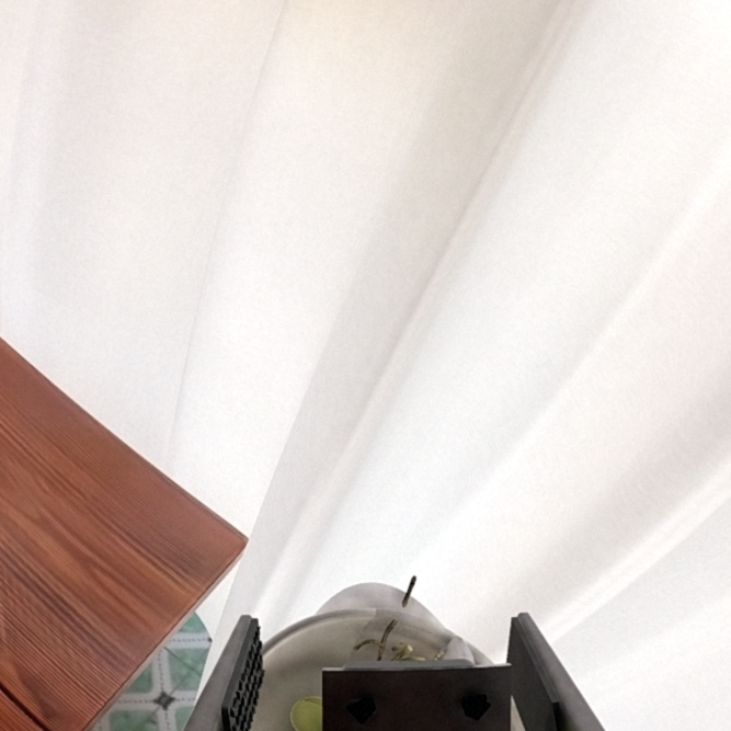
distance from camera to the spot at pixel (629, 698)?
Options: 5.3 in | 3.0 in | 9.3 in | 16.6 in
16.6 in
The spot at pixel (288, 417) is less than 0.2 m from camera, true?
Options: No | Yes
No
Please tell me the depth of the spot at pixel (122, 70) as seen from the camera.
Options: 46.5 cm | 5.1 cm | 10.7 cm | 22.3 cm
46.5 cm
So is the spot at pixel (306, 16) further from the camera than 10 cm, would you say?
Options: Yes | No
Yes
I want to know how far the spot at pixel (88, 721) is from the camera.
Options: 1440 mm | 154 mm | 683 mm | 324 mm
324 mm
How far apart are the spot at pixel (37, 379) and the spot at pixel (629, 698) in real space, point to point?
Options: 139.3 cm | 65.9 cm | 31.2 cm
65.9 cm
